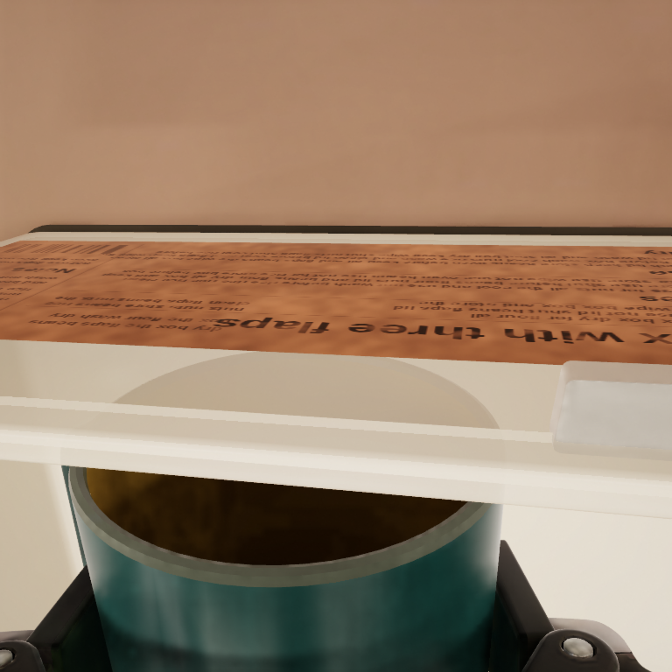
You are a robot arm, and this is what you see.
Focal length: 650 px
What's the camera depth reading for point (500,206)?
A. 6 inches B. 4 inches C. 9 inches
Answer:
A.
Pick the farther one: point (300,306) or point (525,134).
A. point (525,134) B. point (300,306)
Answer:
A.
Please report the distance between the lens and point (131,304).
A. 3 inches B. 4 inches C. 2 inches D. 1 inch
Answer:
B.
